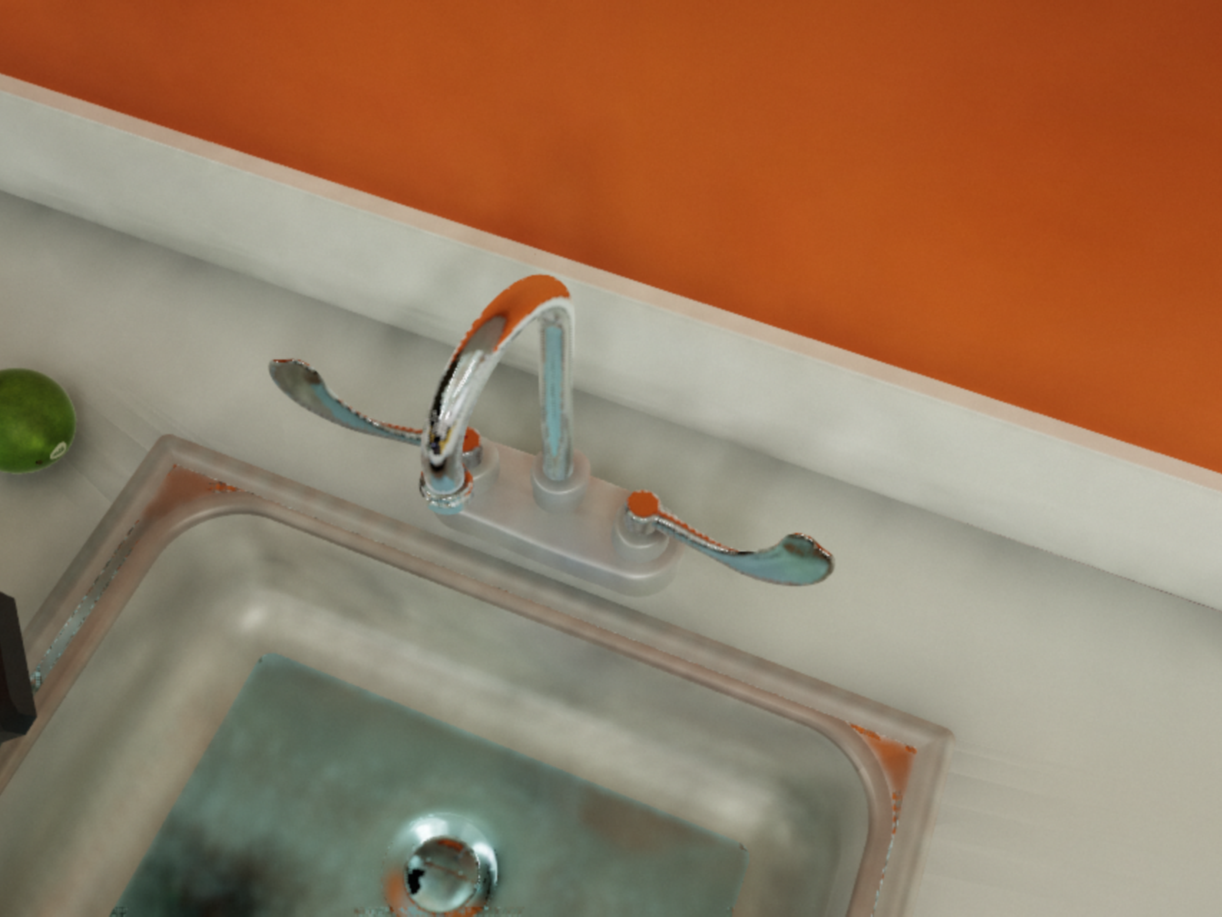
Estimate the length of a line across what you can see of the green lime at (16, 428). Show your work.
Physical span ≈ 5.9 cm
Endpoints: (16, 368), (16, 474)
Apparent span = 474 - 368 = 106 px
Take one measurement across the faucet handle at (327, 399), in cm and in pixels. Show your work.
Physical span ≈ 8.3 cm
Endpoints: (269, 365), (406, 444)
Apparent span = sqrt((406 - 269)^2 + (444 - 365)^2) = 158 px
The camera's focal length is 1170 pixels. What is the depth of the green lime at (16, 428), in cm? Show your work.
Depth = focal length * physical span / apparent span = 1170 * 5.9 / 106 = 65.1 cm
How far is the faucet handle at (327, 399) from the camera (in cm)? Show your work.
Depth = focal length * physical span / apparent span = 1170 * 8.3 / 158 = 61.5 cm
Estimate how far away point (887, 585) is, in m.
0.658
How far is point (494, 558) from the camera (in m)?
0.658
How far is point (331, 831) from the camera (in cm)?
69.1
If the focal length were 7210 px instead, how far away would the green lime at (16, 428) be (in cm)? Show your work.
Depth = focal length * physical span / apparent span = 7210 * 5.9 / 106 = 401.3 cm
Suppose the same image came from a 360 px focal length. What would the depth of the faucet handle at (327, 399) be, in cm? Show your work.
Depth = focal length * physical span / apparent span = 360 * 8.3 / 158 = 18.9 cm
